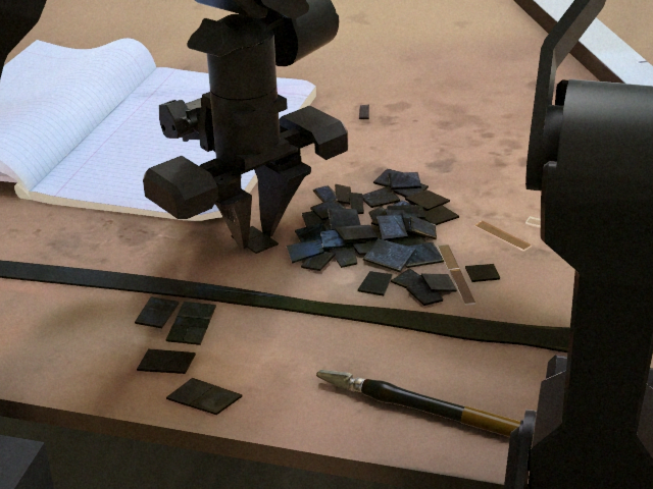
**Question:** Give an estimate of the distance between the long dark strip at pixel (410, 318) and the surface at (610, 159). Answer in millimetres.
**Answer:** 545 millimetres.

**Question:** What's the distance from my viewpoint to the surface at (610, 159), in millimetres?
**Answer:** 448 millimetres.

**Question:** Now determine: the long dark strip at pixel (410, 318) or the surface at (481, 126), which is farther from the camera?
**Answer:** The surface at (481, 126).

